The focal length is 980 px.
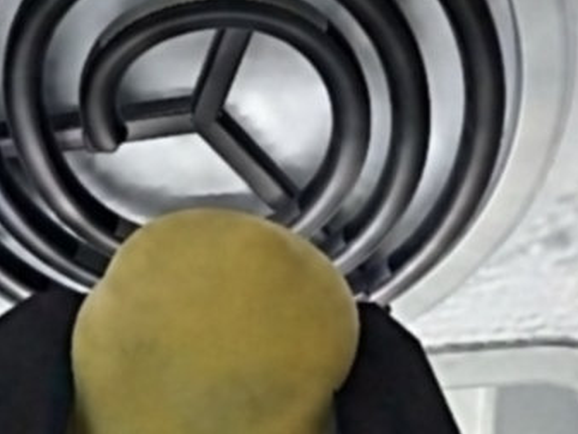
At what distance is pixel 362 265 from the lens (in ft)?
0.63

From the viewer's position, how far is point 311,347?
105mm

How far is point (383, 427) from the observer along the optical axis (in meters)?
0.11

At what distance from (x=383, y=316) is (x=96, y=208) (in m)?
0.07

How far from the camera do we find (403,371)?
0.374 ft

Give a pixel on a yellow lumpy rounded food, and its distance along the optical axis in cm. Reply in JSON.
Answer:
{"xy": [218, 412], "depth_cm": 10.2}

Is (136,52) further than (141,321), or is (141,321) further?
(136,52)

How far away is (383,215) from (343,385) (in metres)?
0.07

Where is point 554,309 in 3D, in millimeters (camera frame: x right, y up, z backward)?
(58, -20, -216)

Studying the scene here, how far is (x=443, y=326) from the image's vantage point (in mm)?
218

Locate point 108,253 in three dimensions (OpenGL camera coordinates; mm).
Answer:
(-33, -7, -177)

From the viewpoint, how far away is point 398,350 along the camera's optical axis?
4.61 inches

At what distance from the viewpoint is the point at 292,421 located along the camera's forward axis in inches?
4.19

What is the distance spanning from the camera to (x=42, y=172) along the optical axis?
0.17 m
